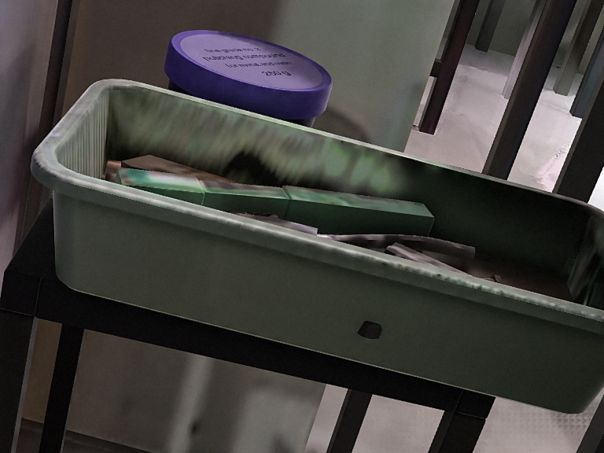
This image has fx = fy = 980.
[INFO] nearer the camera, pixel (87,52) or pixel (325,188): Pixel (325,188)
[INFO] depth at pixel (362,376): 45 cm
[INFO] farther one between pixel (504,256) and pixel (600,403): Pixel (600,403)
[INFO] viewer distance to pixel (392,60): 77 cm
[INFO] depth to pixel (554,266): 52 cm
